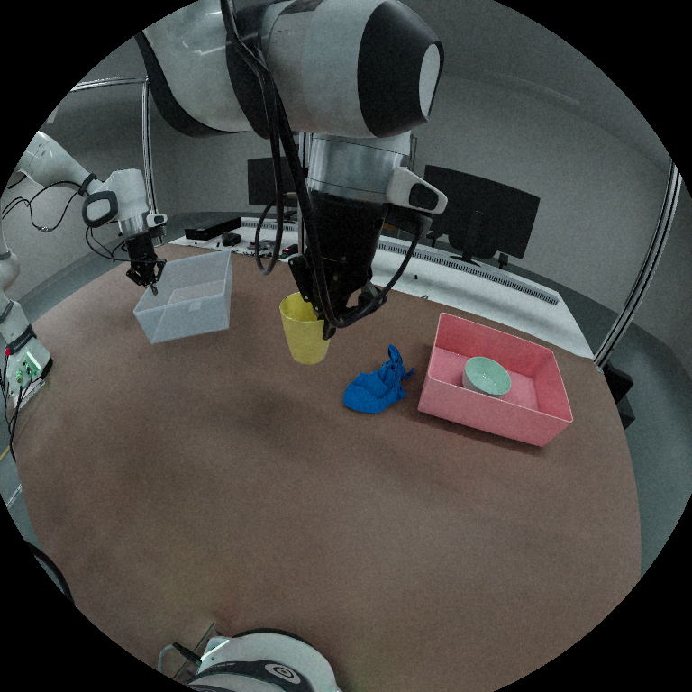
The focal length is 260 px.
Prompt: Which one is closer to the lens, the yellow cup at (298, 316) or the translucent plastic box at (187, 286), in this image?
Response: The yellow cup is closer to the camera.

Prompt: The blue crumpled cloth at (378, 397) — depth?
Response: It's about 495 mm away.

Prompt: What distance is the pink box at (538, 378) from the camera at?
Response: 543 mm, roughly.

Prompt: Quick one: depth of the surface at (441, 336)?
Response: The surface at (441, 336) sits about 631 mm away.

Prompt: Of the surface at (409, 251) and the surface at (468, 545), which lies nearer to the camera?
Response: The closer one is the surface at (409, 251).

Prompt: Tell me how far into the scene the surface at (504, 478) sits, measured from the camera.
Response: It's roughly 375 mm from the lens.

